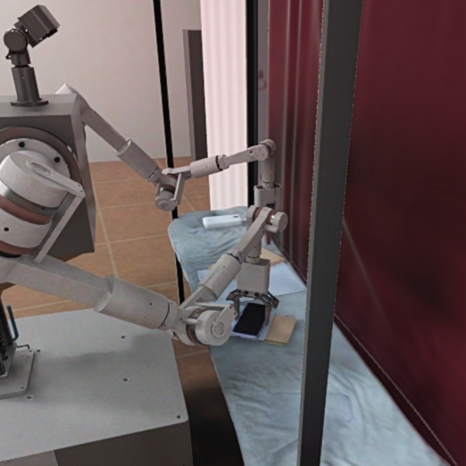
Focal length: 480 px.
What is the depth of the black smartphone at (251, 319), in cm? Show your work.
True size ≈ 7.7 cm
Edge pixels: (237, 317), (264, 322)
Size in the image = √((264 - 237)² + (322 - 317)²) = 27 px
Distance = focal length × true size / size in the image = 480 × 7.7 / 27 = 136.9 cm
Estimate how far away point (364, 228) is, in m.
1.634
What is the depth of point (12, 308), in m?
2.204
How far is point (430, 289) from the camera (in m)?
1.392
